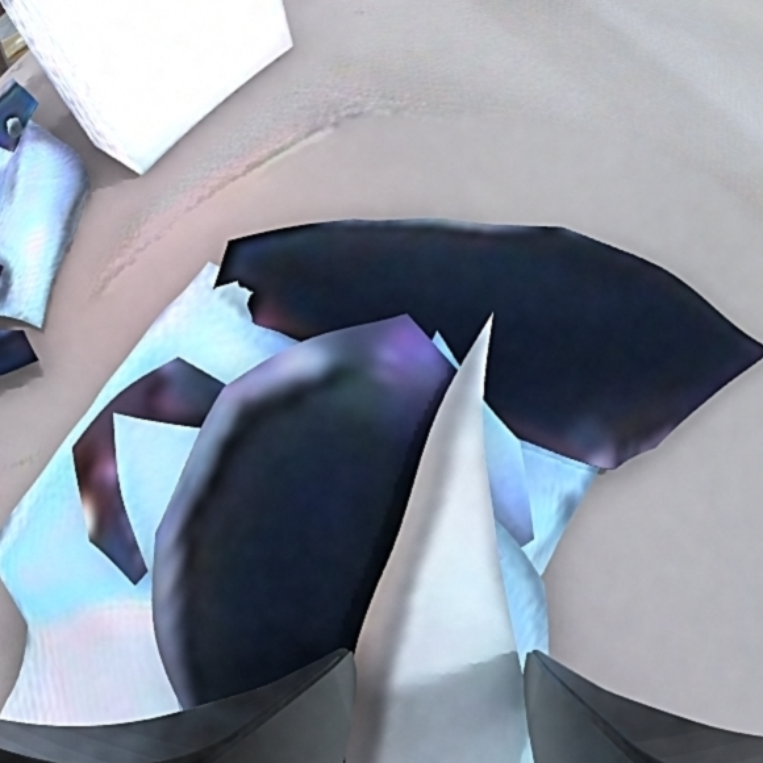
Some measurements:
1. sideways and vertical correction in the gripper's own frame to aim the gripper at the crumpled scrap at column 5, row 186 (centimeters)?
Left 23.3 cm and up 12.3 cm
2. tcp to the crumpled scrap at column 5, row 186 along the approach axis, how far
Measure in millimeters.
149 mm
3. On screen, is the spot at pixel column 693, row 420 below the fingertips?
No
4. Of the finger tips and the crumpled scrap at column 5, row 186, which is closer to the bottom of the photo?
The finger tips
